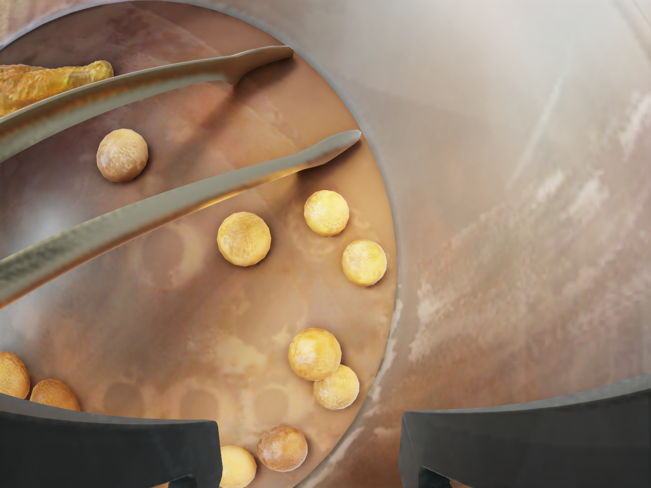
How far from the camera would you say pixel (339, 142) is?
Pixel (339, 142) sits 154 mm from the camera.

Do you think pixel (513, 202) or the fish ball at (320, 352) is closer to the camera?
The nearer to the camera, of pixel (513, 202) and the fish ball at (320, 352), is pixel (513, 202).

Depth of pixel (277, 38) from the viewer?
The depth at pixel (277, 38) is 179 mm.

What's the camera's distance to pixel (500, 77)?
In this image, the depth of pixel (500, 77) is roughly 107 mm.

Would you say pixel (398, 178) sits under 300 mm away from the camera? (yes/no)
Yes.

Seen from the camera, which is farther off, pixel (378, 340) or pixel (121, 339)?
Of the pair pixel (378, 340) and pixel (121, 339), the one farther out is pixel (378, 340).

